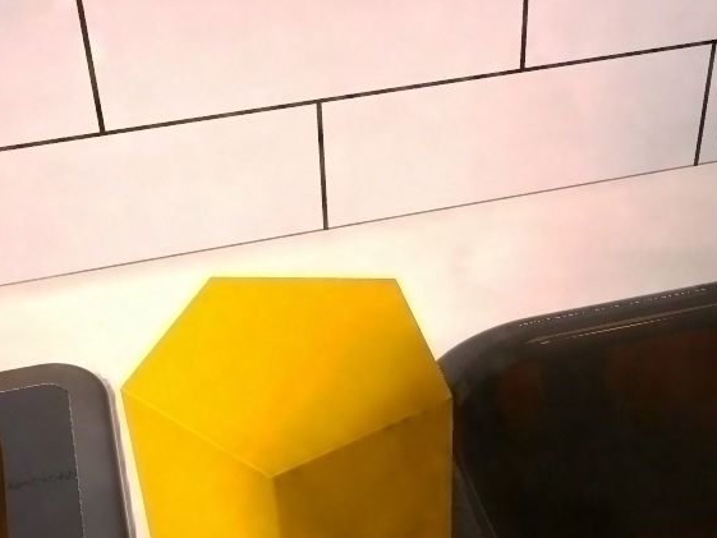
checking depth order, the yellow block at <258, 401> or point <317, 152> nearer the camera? the yellow block at <258, 401>
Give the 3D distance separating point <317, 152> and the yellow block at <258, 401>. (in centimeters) roughly 15.9 cm
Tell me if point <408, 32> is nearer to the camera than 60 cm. yes
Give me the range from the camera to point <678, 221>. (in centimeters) roughly 31.5 cm
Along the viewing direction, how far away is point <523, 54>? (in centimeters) roughly 30.4 cm
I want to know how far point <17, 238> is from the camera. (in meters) roughly 0.297 m
